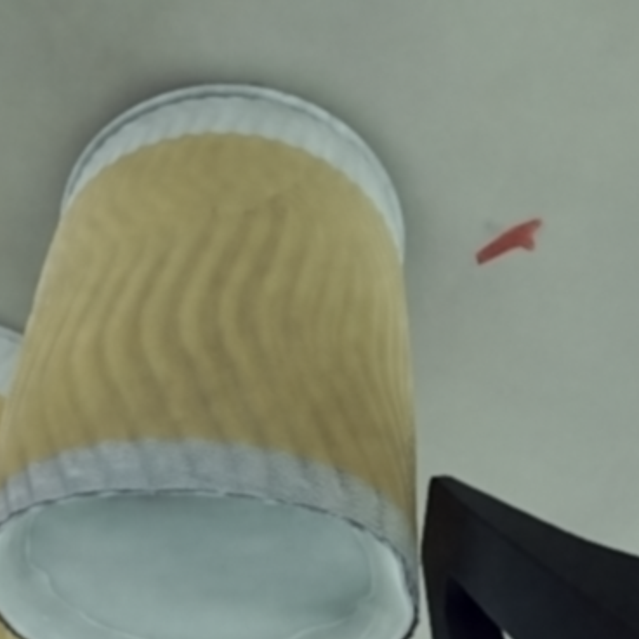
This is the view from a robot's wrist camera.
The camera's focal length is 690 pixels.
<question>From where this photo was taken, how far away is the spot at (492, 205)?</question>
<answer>It's roughly 5.4 in from the lens.</answer>
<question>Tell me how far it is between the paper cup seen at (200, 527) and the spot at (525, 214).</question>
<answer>That's roughly 3.9 in.</answer>
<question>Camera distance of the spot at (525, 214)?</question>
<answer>Approximately 5.5 in.</answer>
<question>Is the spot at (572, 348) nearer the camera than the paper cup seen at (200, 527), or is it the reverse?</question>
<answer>The paper cup seen at (200, 527) is closest.</answer>
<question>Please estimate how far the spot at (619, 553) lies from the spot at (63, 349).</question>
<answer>I'd say 2.4 in.</answer>
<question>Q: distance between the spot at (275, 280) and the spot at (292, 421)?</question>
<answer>They're about 0.8 in apart.</answer>
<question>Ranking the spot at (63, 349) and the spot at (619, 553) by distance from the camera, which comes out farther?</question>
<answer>The spot at (63, 349) is further.</answer>
